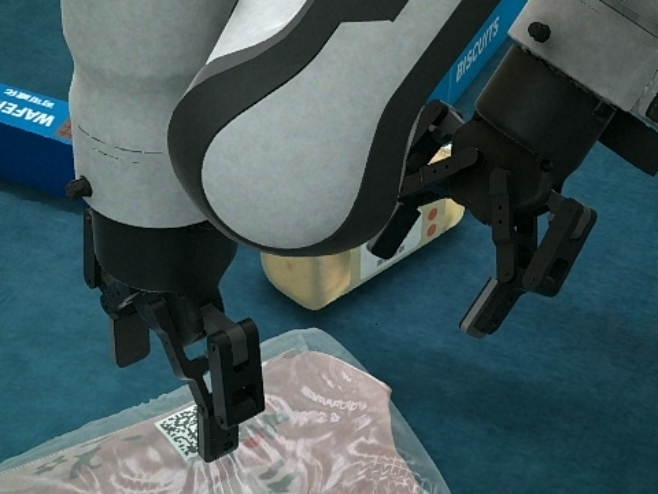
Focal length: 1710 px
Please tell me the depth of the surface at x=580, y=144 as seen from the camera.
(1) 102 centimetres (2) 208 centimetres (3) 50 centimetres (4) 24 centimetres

1

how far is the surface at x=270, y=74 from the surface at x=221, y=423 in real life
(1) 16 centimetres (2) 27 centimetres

2

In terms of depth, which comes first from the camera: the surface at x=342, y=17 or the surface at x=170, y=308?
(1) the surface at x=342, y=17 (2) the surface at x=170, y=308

1

